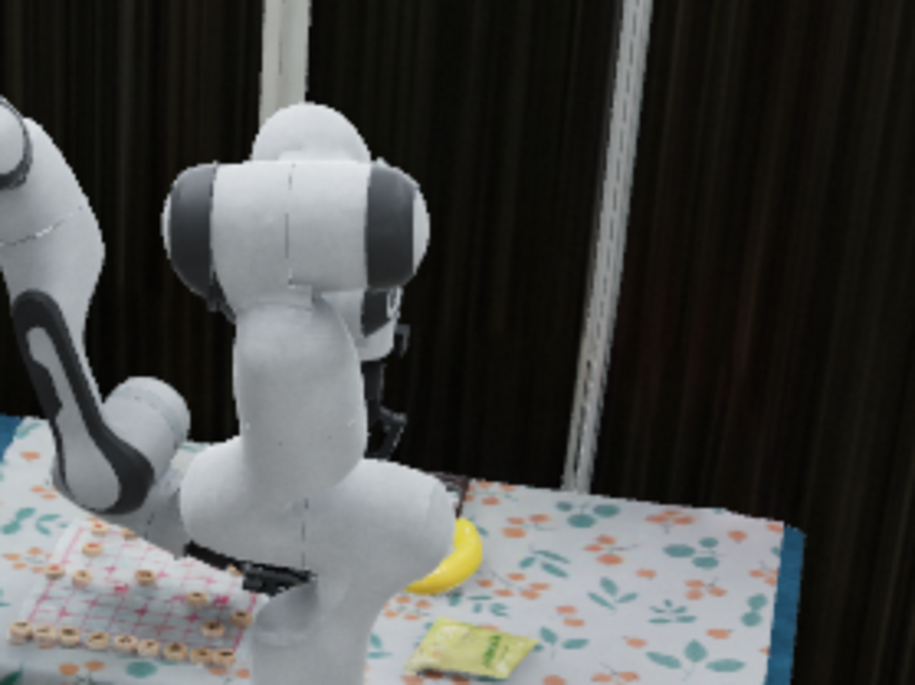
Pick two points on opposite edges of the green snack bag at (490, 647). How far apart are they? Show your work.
Real size ≈ 12.3 cm
Edges: (420, 645), (531, 649)
Size in pixels = √((531 - 420)² + (649 - 645)²) = 111 px
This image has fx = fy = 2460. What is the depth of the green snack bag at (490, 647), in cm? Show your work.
Depth = focal length × real size / size in pixels = 2460 × 12.3 / 111 = 272.6 cm
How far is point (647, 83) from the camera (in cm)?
296.8
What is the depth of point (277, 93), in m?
3.00
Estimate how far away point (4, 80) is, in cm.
312.6
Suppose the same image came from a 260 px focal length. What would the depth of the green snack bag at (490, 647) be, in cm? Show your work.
Depth = focal length × real size / size in pixels = 260 × 12.3 / 111 = 28.8 cm
